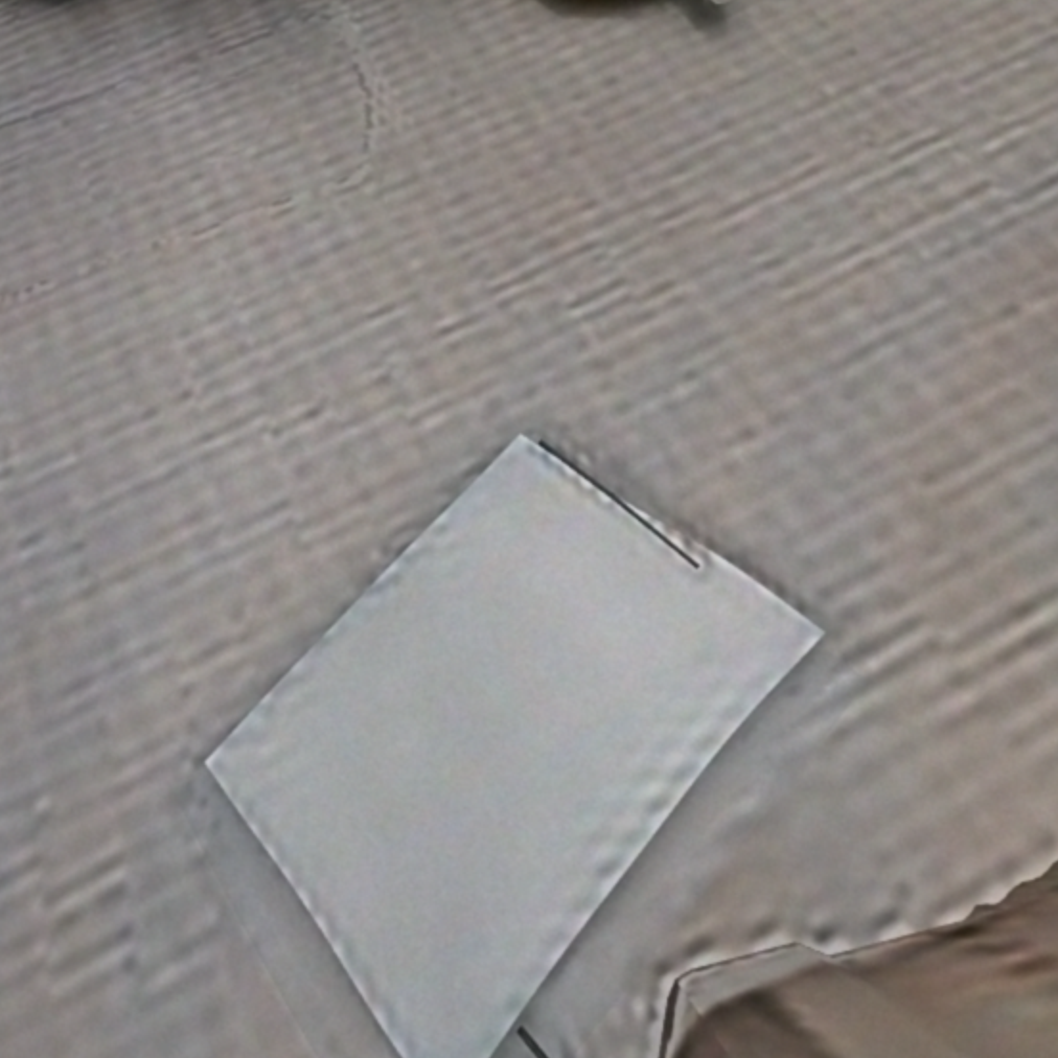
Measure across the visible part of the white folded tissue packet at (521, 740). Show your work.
Physical size ≈ 14.7 cm
Endpoints: (297, 1023), (684, 535)
Size in the image = √((684 − 297)² + (1023 − 535)²) = 623 px
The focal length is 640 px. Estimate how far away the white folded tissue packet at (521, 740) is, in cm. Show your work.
Depth = focal length × physical size / size in the image = 640 × 14.7 / 623 = 15.1 cm
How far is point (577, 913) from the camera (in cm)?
14.4
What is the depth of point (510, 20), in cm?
24.7
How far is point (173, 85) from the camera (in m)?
0.25
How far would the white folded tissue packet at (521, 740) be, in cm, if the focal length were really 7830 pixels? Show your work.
Depth = focal length × physical size / size in the image = 7830 × 14.7 / 623 = 184.8 cm
